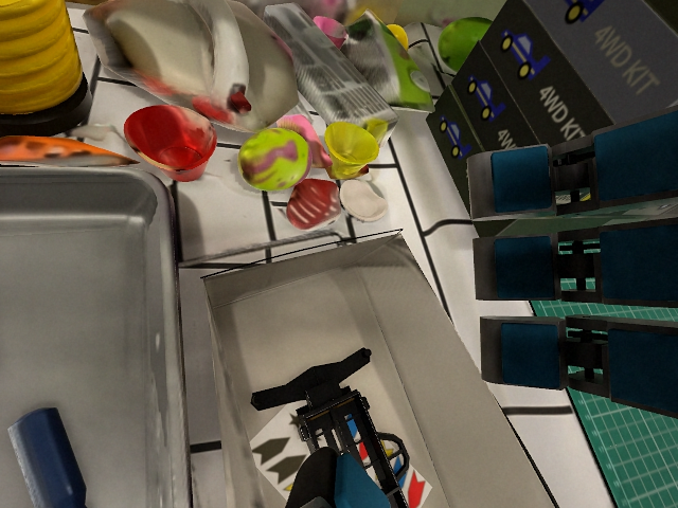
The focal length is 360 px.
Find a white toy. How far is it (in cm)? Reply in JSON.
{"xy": [232, 91], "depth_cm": 26.3}
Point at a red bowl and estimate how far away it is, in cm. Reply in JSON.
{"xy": [168, 132], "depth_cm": 28.2}
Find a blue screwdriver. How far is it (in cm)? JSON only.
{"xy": [42, 476], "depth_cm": 16.3}
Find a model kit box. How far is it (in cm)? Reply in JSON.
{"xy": [493, 127], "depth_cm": 28.1}
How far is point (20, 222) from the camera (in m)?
0.22
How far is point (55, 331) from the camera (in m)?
0.21
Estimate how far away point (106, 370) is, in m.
0.20
